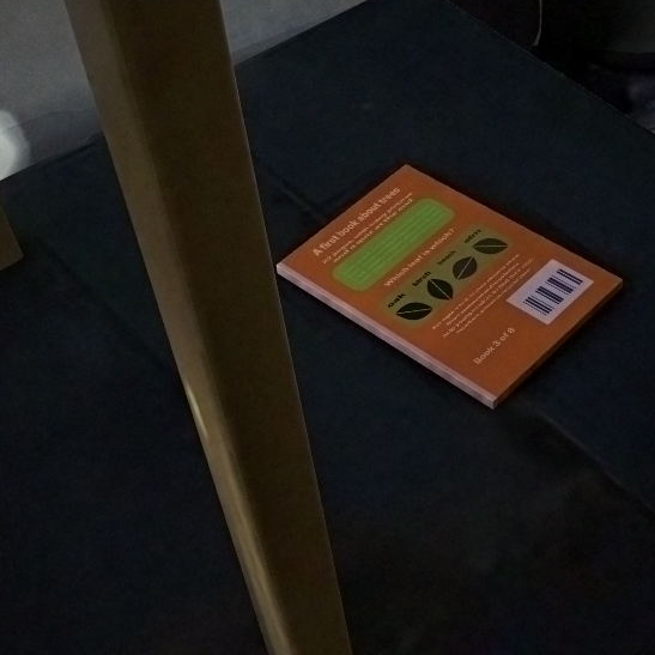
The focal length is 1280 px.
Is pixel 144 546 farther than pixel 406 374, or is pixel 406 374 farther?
pixel 406 374

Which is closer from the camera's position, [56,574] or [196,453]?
[56,574]

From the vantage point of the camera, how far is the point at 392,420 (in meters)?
0.798

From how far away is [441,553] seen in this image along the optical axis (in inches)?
28.70

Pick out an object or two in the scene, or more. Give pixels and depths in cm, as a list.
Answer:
- picture book [478,268]: 86.9 cm

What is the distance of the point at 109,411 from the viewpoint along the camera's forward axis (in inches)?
32.45

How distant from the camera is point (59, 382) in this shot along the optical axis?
2.773 feet

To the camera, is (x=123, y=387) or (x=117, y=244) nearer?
(x=123, y=387)

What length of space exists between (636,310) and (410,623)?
0.273m

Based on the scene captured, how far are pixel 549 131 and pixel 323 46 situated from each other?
8.52 inches

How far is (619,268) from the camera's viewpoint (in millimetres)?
869

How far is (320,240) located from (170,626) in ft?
1.010

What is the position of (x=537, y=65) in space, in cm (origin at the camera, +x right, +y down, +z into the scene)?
(16.8, -21.0, 103.1)

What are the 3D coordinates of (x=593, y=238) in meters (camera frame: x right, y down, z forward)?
(0.185, -0.062, 0.891)

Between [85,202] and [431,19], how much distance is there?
339 mm

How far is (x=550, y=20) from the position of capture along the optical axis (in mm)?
1700

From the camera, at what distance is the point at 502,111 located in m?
0.995

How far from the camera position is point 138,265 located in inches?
36.01
